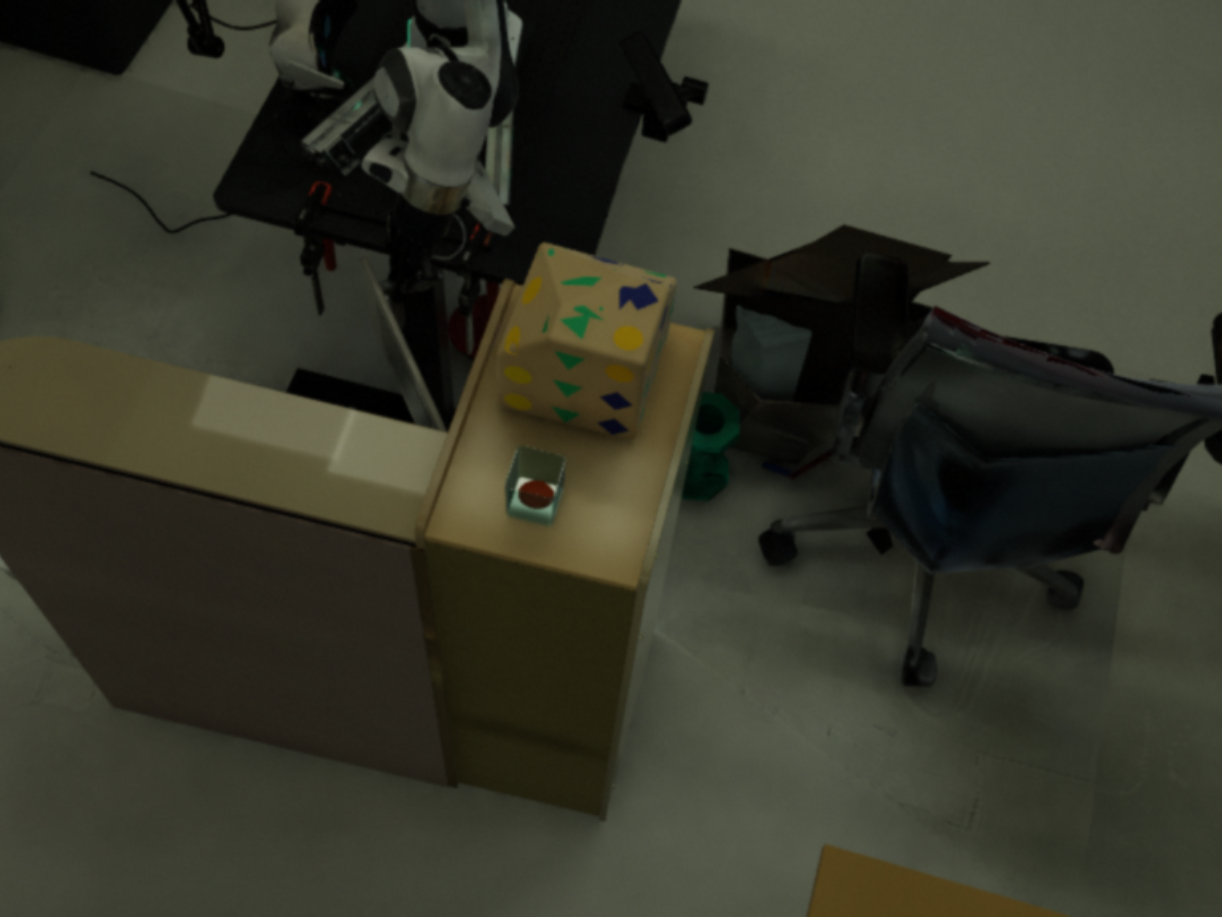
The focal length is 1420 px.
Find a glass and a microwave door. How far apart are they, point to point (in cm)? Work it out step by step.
Glass: pixel (549, 465), depth ≈ 169.1 cm
Microwave door: pixel (406, 368), depth ≈ 185.6 cm
Gap in the image plane ≈ 24.5 cm
Depth gap = 185.6 − 169.1 = 16.5 cm
Straight-line distance = √(gap in the image plane² + depth gap²) = √(24.5² + 16.5²) = 29.5 cm
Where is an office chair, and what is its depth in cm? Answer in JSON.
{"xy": [1015, 449], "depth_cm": 228.5}
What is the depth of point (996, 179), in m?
3.44
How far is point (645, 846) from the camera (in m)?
2.54
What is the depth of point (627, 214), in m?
3.23
